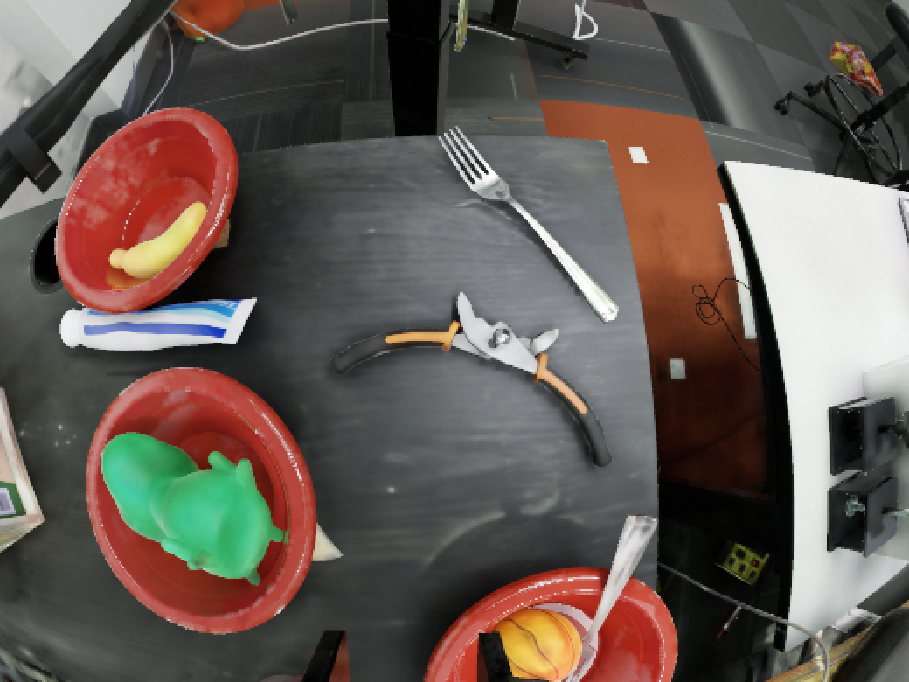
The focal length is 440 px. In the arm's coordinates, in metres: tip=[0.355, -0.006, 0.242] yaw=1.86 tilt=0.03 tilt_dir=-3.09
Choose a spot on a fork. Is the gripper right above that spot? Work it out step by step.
Fork: at (638, 525)
Spot straight below the gripper: (419, 533)
Error right in the image: about 0.118 m
Error up in the image: about 0.019 m
Image right, in the arm's axes = (cos(yaw), sin(yaw)) = (cos(1.86), sin(1.86)) = (-0.285, 0.958)
Image up, in the arm's axes = (-sin(yaw), cos(yaw)) = (-0.958, -0.285)
Move = error right * image right + error up * image up = 0.118 * (-0.285, 0.958) + 0.019 * (-0.958, -0.285) = (-0.052, 0.108) m
Target = tip + move = (0.355, -0.006) + (-0.052, 0.108) = (0.303, 0.102) m
Distance to move = sqrt((-0.052)^2 + 0.108^2) = 0.120 m
Lined up (within 0.02 m)? 0.120 >= 0.02, so no
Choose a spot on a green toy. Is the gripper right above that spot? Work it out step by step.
Green toy: at (194, 513)
Spot straight below the gripper: (419, 533)
Error right in the image: about -0.115 m
Error up in the image: about 0.026 m
Image right, in the arm's axes = (cos(yaw), sin(yaw)) = (cos(1.86), sin(1.86)) = (-0.285, 0.958)
Image up, in the arm's axes = (-sin(yaw), cos(yaw)) = (-0.958, -0.285)
Move = error right * image right + error up * image up = -0.115 * (-0.285, 0.958) + 0.026 * (-0.958, -0.285) = (0.008, -0.118) m
Target = tip + move = (0.355, -0.006) + (0.008, -0.118) = (0.363, -0.124) m
Distance to move = sqrt(0.008^2 + (-0.118)^2) = 0.118 m
Lined up (within 0.02 m)? 0.118 >= 0.02, so no
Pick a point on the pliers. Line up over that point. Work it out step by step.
Pliers: at (486, 336)
Spot straight below the gripper: (419, 533)
Error right in the image: about 0.044 m
Error up in the image: about 0.134 m
Image right, in the arm's axes = (cos(yaw), sin(yaw)) = (cos(1.86), sin(1.86)) = (-0.285, 0.958)
Image up, in the arm's axes = (-sin(yaw), cos(yaw)) = (-0.958, -0.285)
Move = error right * image right + error up * image up = 0.044 * (-0.285, 0.958) + 0.134 * (-0.958, -0.285) = (-0.141, 0.004) m
Target = tip + move = (0.355, -0.006) + (-0.141, 0.004) = (0.214, -0.002) m
Distance to move = sqrt((-0.141)^2 + 0.004^2) = 0.141 m
Already lined up (within 0.02 m)? 0.141 >= 0.02, so no
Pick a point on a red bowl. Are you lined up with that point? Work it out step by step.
Red bowl: at (154, 167)
Spot straight below the gripper: (419, 533)
Error right in the image: about -0.235 m
Error up in the image: about 0.285 m
Image right, in the arm's axes = (cos(yaw), sin(yaw)) = (cos(1.86), sin(1.86)) = (-0.285, 0.958)
Image up, in the arm's axes = (-sin(yaw), cos(yaw)) = (-0.958, -0.285)
Move = error right * image right + error up * image up = -0.235 * (-0.285, 0.958) + 0.285 * (-0.958, -0.285) = (-0.206, -0.306) m
Target = tip + move = (0.355, -0.006) + (-0.206, -0.306) = (0.149, -0.312) m
Distance to move = sqrt((-0.206)^2 + (-0.306)^2) = 0.369 m
Lined up (within 0.02 m)? 0.369 >= 0.02, so no
